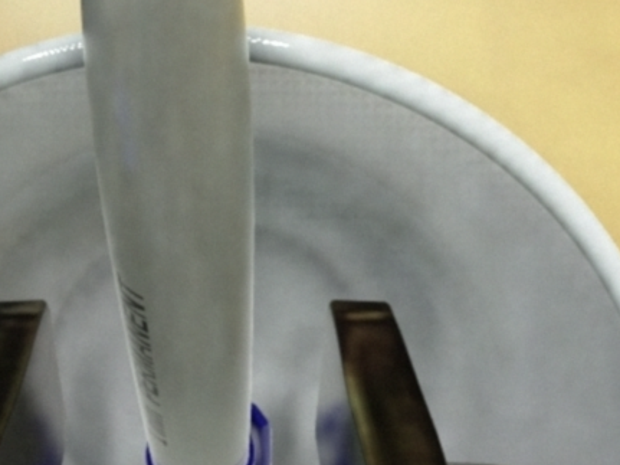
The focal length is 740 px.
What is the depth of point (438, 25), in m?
0.150
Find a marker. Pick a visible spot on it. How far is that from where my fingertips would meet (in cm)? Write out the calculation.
Where the fingertips would meet: pixel (191, 364), depth ≈ 9.2 cm
Marker: pixel (199, 360), depth ≈ 8.1 cm
Ahead = object depth − fingertip depth = 8.1 − 9.2 = -1.1 cm
Right of the fingertips ≈ 0.1 cm
Down from the fingertips ≈ -0.2 cm
Straight-line distance = √(ahead² + right² + down²) = √((-1.1)² + 0.1² + (-0.2)²) = 1.1 cm
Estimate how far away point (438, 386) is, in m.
0.141
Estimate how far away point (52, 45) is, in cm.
6.7
